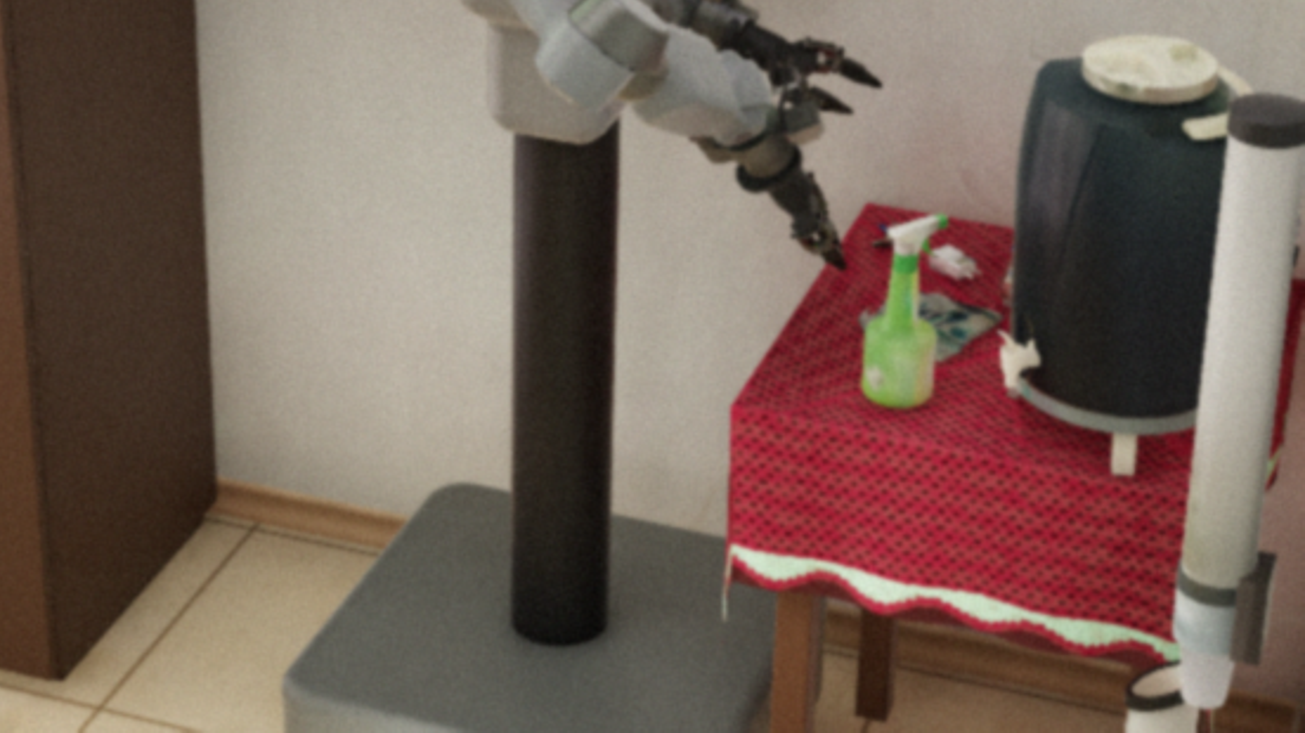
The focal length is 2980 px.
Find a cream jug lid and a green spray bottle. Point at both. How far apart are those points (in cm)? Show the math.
Cream jug lid: at (1180, 67), depth ~ 323.4 cm
Green spray bottle: at (901, 339), depth ~ 341.8 cm
Gap in the image plane ~ 41.5 cm
Depth gap = 341.8 - 323.4 = 18.4 cm
Straight-line distance = sqrt(gap in the image plane**2 + depth gap**2) = sqrt(41.5**2 + 18.4**2) = 45.4 cm
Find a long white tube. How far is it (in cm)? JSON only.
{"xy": [1237, 379], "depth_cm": 267.2}
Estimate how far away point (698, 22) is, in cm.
373.7
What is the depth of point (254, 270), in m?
4.42
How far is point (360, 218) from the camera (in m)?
4.31
